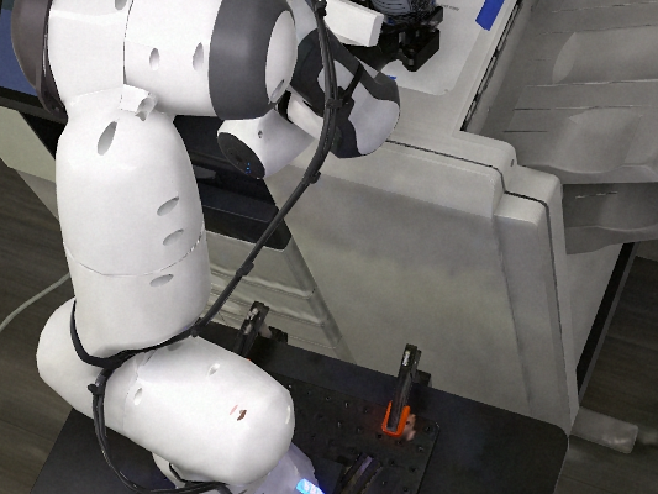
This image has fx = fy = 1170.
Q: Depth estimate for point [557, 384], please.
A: Relative to the camera, point [557, 384] sits at a depth of 1.88 meters.
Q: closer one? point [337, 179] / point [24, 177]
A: Between point [337, 179] and point [24, 177], the one that comes first in depth is point [337, 179].
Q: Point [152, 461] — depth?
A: From the lens, point [152, 461] is about 1.43 meters away.
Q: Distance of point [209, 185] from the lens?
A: Point [209, 185] has a depth from the camera of 1.81 meters.
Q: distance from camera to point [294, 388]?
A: Seen from the camera, point [294, 388] lies at a depth of 1.42 meters.
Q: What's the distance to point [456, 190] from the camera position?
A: The depth of point [456, 190] is 1.44 meters.
